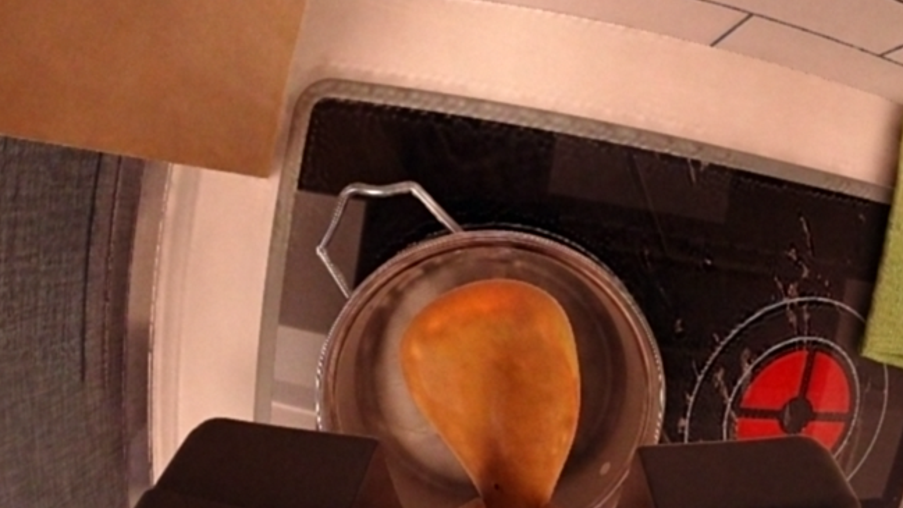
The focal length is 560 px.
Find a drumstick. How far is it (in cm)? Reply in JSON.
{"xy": [490, 366], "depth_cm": 13.0}
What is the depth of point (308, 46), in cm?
18.2
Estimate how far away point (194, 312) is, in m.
0.181
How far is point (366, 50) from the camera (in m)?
0.182
